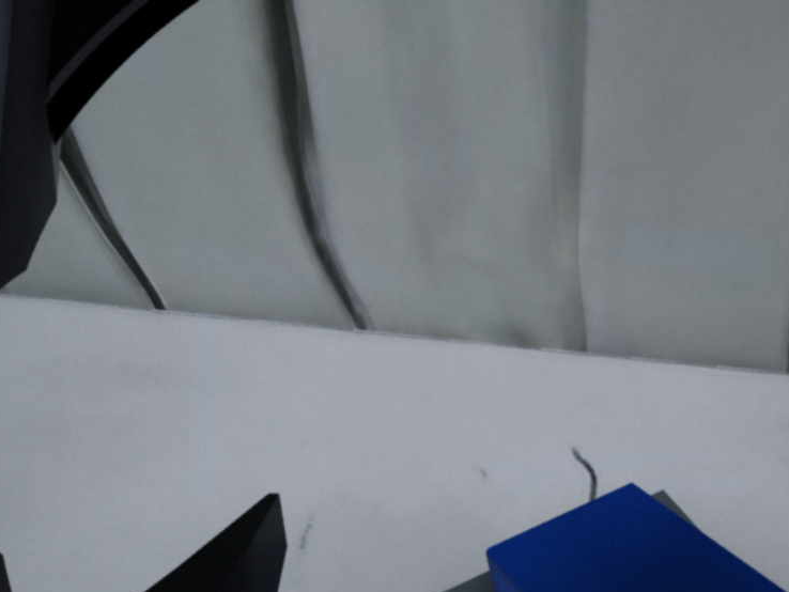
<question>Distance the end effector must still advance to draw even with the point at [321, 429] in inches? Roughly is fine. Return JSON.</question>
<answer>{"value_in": 9}</answer>
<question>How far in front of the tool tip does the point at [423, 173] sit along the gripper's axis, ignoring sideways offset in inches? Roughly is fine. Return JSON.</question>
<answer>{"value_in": 12}</answer>
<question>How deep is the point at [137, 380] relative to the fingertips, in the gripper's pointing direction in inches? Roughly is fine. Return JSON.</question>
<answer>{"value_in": 11}</answer>
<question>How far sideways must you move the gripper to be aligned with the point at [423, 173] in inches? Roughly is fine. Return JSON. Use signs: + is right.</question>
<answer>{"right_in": -2}</answer>
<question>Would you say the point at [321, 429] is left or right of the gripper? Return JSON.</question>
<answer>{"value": "left"}</answer>
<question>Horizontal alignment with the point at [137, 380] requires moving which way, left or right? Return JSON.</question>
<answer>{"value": "left"}</answer>
